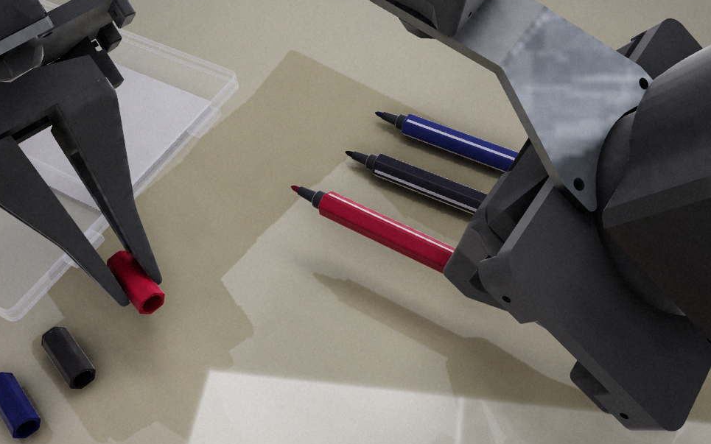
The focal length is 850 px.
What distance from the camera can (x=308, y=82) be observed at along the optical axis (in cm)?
43.2

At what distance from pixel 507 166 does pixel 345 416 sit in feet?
0.438

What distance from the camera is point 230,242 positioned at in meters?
0.373

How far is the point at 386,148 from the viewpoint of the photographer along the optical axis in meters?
0.399

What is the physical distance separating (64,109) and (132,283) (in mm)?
71

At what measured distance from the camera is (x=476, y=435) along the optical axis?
0.308 m

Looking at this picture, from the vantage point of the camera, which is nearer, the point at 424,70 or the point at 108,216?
the point at 108,216

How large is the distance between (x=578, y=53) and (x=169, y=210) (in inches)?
8.82

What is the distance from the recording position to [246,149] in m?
0.407

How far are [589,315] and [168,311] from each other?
0.658 ft

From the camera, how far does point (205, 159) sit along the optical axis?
0.406 meters

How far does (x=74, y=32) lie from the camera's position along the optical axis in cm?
31.3

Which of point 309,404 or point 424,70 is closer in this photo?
point 309,404

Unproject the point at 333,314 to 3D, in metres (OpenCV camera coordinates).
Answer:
(-0.009, 0.038, 0.345)

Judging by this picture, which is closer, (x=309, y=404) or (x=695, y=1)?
(x=309, y=404)

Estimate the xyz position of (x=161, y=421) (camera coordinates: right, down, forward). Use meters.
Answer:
(-0.074, 0.076, 0.323)

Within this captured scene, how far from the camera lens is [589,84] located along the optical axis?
8.63 inches
